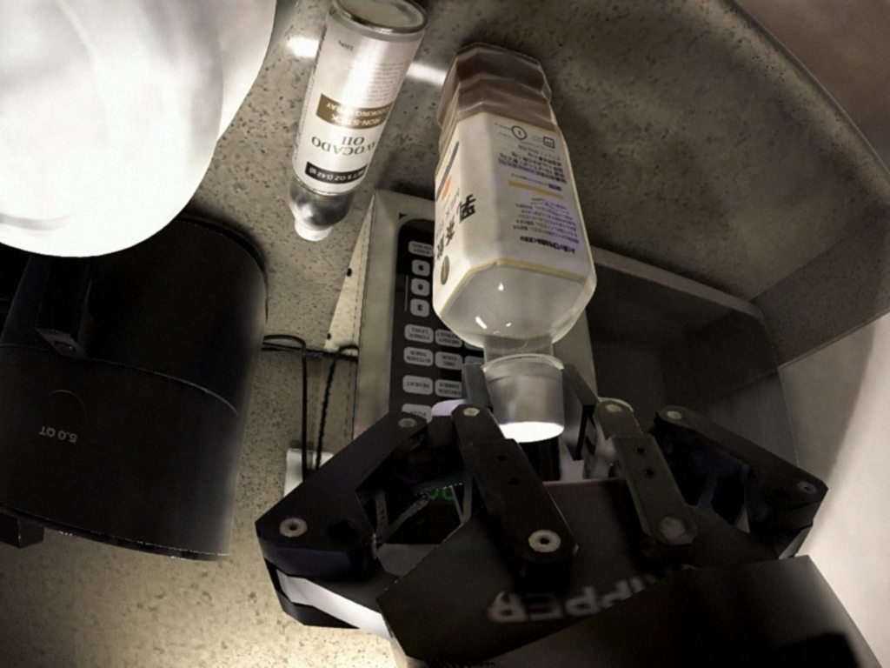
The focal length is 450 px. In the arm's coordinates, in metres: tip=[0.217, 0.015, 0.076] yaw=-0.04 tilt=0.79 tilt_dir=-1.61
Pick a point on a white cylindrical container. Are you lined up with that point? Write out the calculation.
White cylindrical container: pixel (321, 184)
Where the gripper would land if lowered straight down: (494, 145)
Offset right in the image ~ -0.107 m
Offset up in the image ~ -0.037 m
Image right, in the arm's axes = (cos(yaw), sin(yaw)) = (cos(-0.04), sin(-0.04)) = (0.999, -0.040)
Image up, in the arm's axes = (-sin(yaw), cos(yaw)) = (0.040, 0.999)
Move = offset right * image right + offset up * image up = -0.107 * (0.999, -0.040) + (-0.037) * (0.040, 0.999) = (-0.108, -0.033) m
New position = tip + move = (0.217, 0.015) + (-0.108, -0.033) = (0.109, -0.018) m
Length of the move = sqrt((-0.108)**2 + (-0.033)**2) = 0.113 m
Lined up (within 0.02 m)? 0.113 >= 0.02, so no
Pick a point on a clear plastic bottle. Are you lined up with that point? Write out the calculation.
Clear plastic bottle: pixel (499, 217)
Where the gripper would land if lowered straight down: (494, 145)
Offset right in the image ~ -0.009 m
Offset up in the image ~ 0.041 m, ignoring height (the point only appears below the landing spot because of the viewpoint)
Image right, in the arm's axes = (cos(yaw), sin(yaw)) = (cos(-0.04), sin(-0.04)) = (0.999, -0.040)
Image up, in the arm's axes = (-sin(yaw), cos(yaw)) = (0.040, 0.999)
Move = offset right * image right + offset up * image up = -0.009 * (0.999, -0.040) + 0.041 * (0.040, 0.999) = (-0.007, 0.041) m
New position = tip + move = (0.217, 0.015) + (-0.007, 0.041) = (0.210, 0.056) m
Length of the move = sqrt((-0.007)**2 + 0.041**2) = 0.042 m
Lined up (within 0.02 m)? 0.042 >= 0.02, so no
